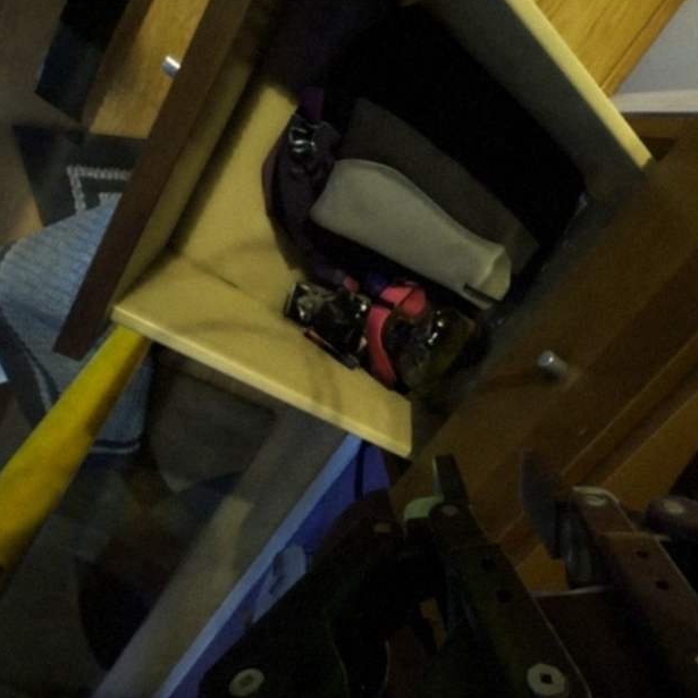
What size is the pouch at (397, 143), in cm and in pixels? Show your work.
Real span ≈ 22.6 cm
Edges: (329, 75), (523, 268)
Span in the image = √((523 − 329)² + (268 − 75)²) = 274 px
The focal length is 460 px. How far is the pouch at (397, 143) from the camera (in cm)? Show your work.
Depth = focal length × real span ÷ span in the image = 460 × 22.6 ÷ 274 = 37.9 cm
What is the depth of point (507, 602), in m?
0.08
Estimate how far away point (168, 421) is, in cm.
134.6
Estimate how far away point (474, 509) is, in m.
0.31
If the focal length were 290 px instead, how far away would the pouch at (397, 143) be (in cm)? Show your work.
Depth = focal length × real span ÷ span in the image = 290 × 22.6 ÷ 274 = 23.9 cm
